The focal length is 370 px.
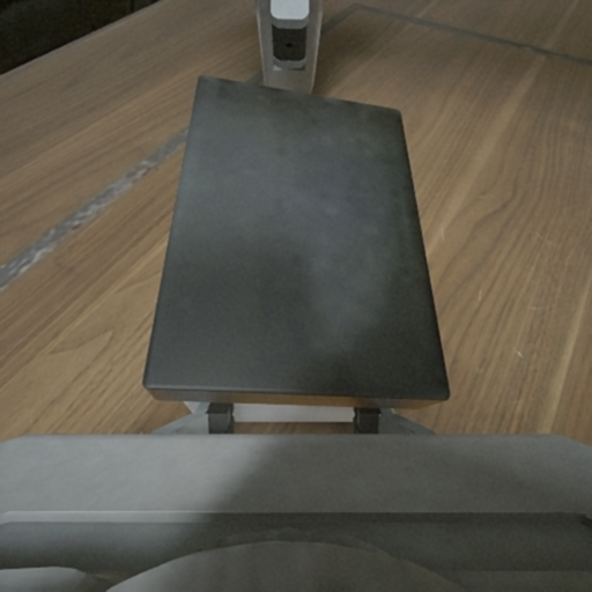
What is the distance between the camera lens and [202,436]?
0.12m

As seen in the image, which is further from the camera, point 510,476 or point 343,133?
point 343,133

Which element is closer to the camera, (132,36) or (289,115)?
(289,115)

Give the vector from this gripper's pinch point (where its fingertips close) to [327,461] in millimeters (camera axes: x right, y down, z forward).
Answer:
(10, -7, -69)

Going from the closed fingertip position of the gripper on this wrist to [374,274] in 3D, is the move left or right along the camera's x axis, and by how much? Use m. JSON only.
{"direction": "right", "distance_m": 0.034}

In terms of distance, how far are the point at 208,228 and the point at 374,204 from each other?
0.08 metres

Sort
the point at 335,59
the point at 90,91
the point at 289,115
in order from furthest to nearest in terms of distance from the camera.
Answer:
the point at 335,59 > the point at 90,91 > the point at 289,115

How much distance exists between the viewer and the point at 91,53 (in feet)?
1.49

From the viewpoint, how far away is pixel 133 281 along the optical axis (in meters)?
0.27

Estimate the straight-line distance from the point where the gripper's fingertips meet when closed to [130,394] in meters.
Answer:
0.11

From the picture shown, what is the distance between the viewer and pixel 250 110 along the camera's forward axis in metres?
0.18

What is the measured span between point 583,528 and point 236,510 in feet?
0.27

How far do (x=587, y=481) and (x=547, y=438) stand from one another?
0.069ft

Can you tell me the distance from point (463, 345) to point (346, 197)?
0.435 ft

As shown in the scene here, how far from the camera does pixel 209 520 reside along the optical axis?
0.09 metres

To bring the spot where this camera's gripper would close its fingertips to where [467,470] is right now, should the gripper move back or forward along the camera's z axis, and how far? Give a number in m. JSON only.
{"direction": "back", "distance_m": 0.073}

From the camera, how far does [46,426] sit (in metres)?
0.21

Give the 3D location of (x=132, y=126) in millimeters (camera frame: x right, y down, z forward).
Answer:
(-165, -171, 370)

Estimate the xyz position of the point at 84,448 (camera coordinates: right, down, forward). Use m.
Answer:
(-0.066, 0.047, 0.115)

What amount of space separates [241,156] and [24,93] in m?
0.39

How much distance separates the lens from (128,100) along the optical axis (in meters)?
0.40

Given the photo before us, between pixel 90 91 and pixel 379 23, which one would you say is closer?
pixel 90 91

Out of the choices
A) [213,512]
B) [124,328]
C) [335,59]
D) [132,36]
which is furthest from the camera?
[132,36]

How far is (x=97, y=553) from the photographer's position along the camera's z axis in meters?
0.08

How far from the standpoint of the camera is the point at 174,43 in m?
0.47

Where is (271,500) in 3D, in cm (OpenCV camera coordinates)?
(-0.6, 5.2, 9.3)

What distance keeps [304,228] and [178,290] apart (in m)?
0.06
